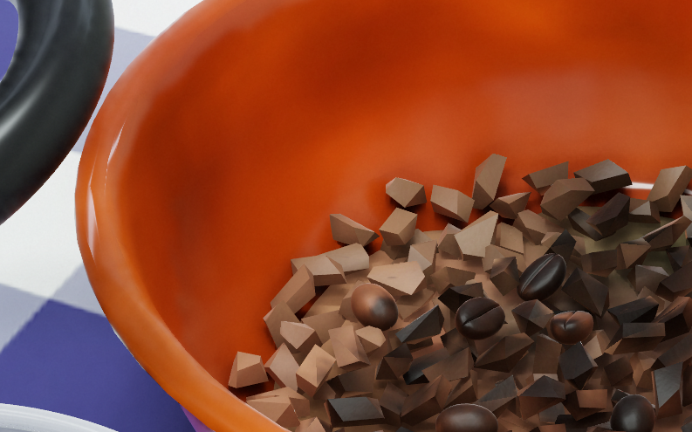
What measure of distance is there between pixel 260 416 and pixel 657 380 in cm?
9.0

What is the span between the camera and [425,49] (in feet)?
1.586

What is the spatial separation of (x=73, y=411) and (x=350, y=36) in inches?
3.18

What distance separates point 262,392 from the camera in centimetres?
44.8

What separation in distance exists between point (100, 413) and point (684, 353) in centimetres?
9.8

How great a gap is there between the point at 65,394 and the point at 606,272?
0.310 ft

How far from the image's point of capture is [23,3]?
35.3cm

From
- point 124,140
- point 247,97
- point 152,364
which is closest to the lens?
point 152,364

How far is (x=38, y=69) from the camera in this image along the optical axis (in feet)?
1.111

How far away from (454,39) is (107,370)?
3.34 inches

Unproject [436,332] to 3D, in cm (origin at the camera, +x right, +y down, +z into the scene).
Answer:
(1.5, 1.9, 45.4)

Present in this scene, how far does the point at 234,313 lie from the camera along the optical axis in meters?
0.454

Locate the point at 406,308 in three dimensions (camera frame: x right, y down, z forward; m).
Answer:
(0.010, 0.016, 0.464)

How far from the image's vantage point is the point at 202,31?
45.3 cm

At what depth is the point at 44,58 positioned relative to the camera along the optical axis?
34.0 centimetres

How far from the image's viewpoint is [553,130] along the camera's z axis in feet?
1.612

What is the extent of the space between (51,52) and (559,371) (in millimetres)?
140

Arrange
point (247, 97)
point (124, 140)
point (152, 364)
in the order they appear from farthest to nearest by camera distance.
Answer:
point (247, 97) > point (124, 140) > point (152, 364)

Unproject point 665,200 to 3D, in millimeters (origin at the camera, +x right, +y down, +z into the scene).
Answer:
(56, -3, 483)

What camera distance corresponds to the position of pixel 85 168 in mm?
421

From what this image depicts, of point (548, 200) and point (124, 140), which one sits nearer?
point (124, 140)

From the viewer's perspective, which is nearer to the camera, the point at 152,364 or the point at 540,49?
the point at 152,364

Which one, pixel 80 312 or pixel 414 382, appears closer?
pixel 414 382
